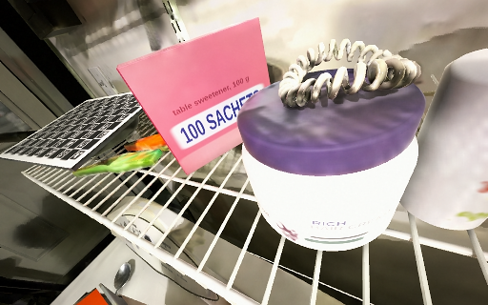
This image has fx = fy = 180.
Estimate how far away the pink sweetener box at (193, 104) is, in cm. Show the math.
True size ≈ 14.5 cm
Endpoints: (150, 120), (269, 78)
Size in pixels = √((269 − 150)² + (120 − 78)²) = 126 px
Distance = focal length × true size / size in pixels = 180 × 14.5 / 126 = 20.7 cm
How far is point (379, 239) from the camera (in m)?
0.54
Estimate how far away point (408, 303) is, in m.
0.73
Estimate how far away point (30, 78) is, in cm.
107.9
